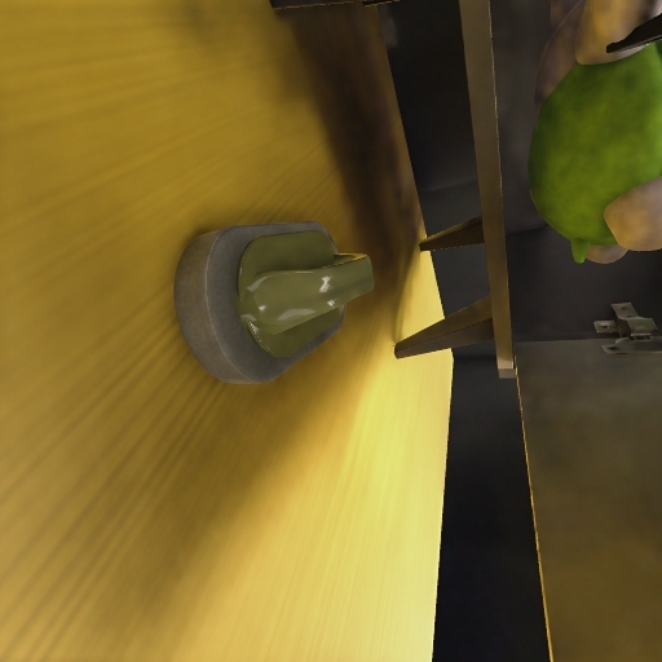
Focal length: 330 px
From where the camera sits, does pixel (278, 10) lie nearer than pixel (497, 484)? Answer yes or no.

yes

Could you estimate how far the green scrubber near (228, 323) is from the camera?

5.7 inches

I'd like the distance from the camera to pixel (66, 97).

4.5 inches

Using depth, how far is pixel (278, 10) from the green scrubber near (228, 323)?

9.7 inches

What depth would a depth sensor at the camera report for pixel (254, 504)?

7.2 inches

